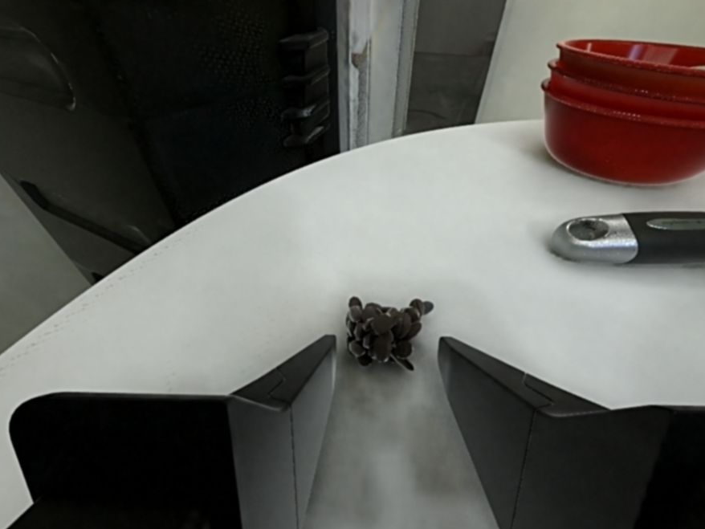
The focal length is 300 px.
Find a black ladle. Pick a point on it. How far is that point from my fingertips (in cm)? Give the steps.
Where the fingertips would meet: pixel (387, 350), depth ≈ 11.0 cm
Black ladle: pixel (640, 248), depth ≈ 15.8 cm
Ahead = object depth − fingertip depth = 15.8 − 11.0 = 4.8 cm
Right of the fingertips ≈ 14.1 cm
Down from the fingertips ≈ -4.2 cm
Total distance = √(ahead² + right² + down²) = √(4.8² + 14.1² + (-4.2)²) = 15.5 cm
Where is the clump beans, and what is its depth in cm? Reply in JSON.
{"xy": [371, 343], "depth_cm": 11.0}
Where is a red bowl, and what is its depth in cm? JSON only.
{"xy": [605, 130], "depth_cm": 21.4}
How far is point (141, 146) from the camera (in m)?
0.277
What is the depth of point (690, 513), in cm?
3.5
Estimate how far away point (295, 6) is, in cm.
35.8
